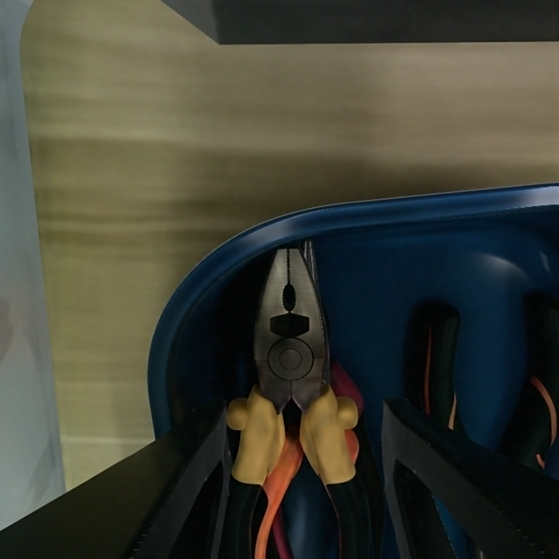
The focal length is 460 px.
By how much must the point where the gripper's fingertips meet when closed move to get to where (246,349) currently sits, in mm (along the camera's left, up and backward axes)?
(19, 5, -80)

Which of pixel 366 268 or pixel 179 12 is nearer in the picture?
pixel 179 12

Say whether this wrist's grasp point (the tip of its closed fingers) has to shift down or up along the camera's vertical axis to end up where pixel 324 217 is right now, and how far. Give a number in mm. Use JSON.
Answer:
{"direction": "up", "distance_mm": 48}

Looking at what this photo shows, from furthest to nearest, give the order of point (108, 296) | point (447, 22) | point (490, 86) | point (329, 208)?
1. point (108, 296)
2. point (490, 86)
3. point (329, 208)
4. point (447, 22)

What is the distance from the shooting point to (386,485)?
0.10 m

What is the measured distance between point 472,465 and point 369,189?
123 millimetres

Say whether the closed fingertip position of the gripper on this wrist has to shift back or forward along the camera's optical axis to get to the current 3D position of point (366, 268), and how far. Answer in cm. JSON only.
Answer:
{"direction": "forward", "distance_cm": 7.1}

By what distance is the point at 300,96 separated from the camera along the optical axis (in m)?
0.16

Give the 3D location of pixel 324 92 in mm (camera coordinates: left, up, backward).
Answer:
(-16, 66, -161)

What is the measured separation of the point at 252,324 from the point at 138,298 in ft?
0.15

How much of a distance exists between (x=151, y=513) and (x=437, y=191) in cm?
15.3

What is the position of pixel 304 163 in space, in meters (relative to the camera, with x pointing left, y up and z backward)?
(-0.009, 0.043, -0.168)

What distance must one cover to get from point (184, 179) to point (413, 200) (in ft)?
0.30

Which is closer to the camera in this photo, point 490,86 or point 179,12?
point 179,12

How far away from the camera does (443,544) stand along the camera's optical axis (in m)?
0.08

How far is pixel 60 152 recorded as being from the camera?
0.17 m

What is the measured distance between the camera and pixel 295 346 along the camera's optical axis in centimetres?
14.4

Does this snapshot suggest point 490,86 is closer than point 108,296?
Yes

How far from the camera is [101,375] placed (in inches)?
7.50

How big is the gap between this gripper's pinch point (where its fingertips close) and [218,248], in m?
0.05

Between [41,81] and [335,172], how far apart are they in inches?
4.29

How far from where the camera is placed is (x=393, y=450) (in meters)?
0.09

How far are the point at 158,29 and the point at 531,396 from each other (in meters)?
0.20

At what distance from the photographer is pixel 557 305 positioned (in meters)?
0.17

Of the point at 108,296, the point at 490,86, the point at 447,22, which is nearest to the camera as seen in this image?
the point at 447,22

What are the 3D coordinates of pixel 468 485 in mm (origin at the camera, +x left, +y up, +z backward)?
(-25, -27, -59)

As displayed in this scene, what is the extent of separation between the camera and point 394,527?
0.298 feet
